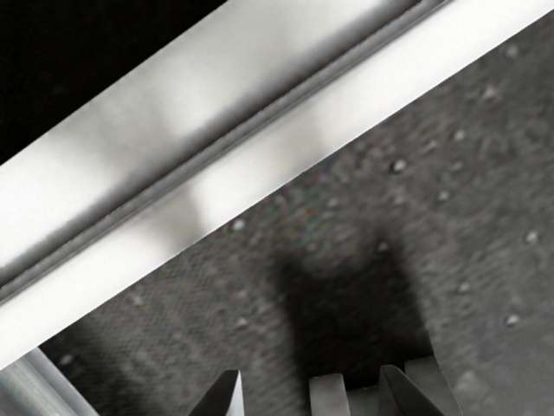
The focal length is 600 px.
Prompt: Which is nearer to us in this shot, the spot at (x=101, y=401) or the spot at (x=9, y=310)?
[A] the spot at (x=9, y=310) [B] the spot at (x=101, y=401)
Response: [A] the spot at (x=9, y=310)

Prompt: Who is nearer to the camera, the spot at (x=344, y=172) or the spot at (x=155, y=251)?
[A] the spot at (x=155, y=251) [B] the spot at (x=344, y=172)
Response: [A] the spot at (x=155, y=251)

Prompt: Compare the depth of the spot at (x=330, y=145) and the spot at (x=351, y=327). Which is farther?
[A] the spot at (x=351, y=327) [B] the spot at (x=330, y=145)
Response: [A] the spot at (x=351, y=327)

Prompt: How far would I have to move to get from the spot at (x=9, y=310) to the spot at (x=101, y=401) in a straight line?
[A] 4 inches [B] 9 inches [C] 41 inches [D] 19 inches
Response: [A] 4 inches

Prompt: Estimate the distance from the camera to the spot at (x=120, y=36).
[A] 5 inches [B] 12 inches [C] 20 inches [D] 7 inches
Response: [D] 7 inches

